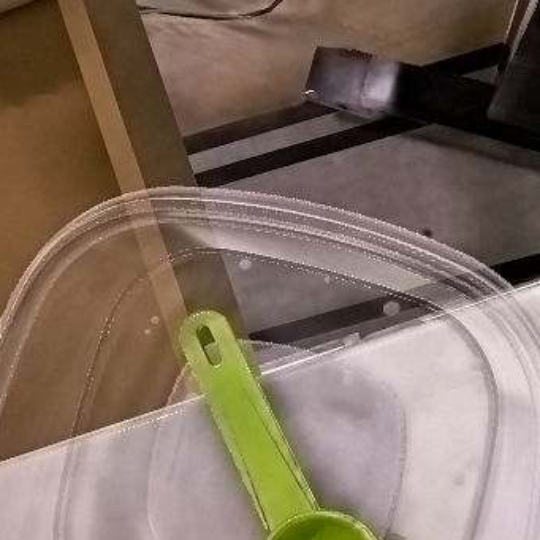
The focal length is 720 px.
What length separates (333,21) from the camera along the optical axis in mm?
1192

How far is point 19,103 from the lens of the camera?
1.621 feet

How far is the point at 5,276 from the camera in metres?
0.489

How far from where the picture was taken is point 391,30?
1.174 m

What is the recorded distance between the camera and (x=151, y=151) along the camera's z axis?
1.297 feet

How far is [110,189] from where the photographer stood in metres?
0.480

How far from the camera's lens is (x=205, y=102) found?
4.016ft

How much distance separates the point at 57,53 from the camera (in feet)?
1.612

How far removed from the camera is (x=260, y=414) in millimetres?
236
